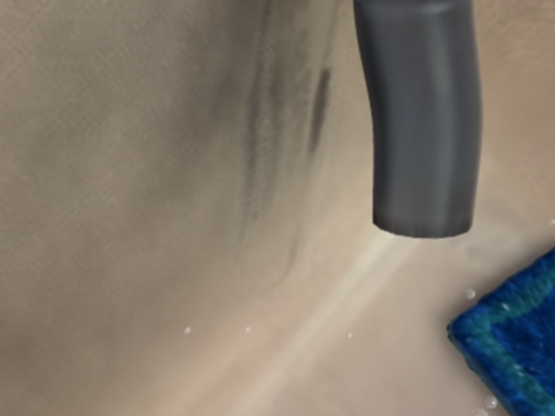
1. How far back from the lens is pixel (x=47, y=368)?
a: 0.843 metres
b: 0.267 metres
c: 0.150 metres
d: 0.475 metres
b
2. How much distance separates the camera from pixel (x=409, y=89)?
a: 0.183 metres
b: 0.390 metres
a
3. Assess if pixel (x=510, y=285) is at a larger distance from the camera than pixel (x=435, y=230).
a: No
b: Yes
b
4. From where this photo was taken, how far away is pixel (x=426, y=367)?
a: 0.370 metres
b: 0.811 metres
a
5. Length of the straight line joining pixel (x=441, y=268) and pixel (x=510, y=285)?
a: 0.015 metres
b: 0.031 metres
c: 0.007 metres
d: 0.066 metres
b
6. What's the range from the camera to pixel (x=470, y=312)?
a: 0.778 metres
b: 0.355 metres
b
7. How far is pixel (x=441, y=268) from me, looking through this camera?
a: 0.373 metres
b: 0.623 metres
c: 0.224 metres
d: 1.039 metres
a
